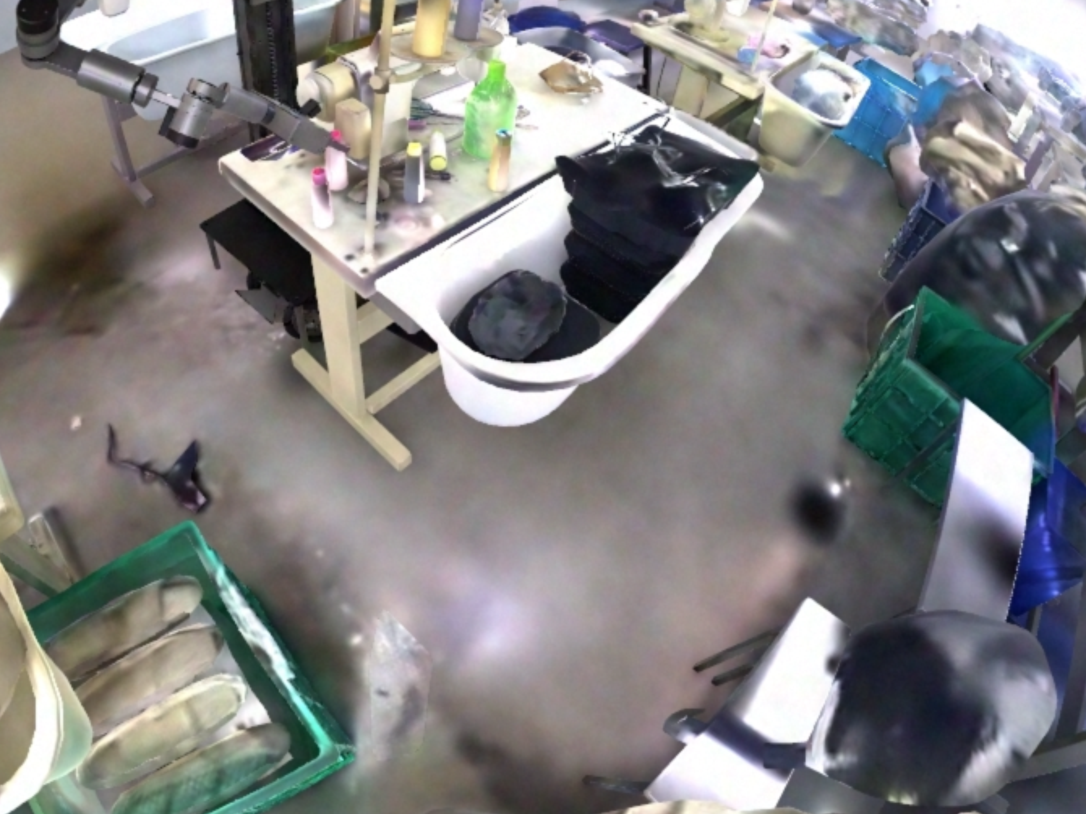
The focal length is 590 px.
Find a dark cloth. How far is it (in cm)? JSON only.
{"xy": [519, 310], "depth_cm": 99.2}
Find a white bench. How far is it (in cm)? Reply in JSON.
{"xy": [976, 514], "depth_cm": 101.7}
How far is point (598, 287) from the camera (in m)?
1.26
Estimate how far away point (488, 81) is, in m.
1.09
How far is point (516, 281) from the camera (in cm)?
104.0
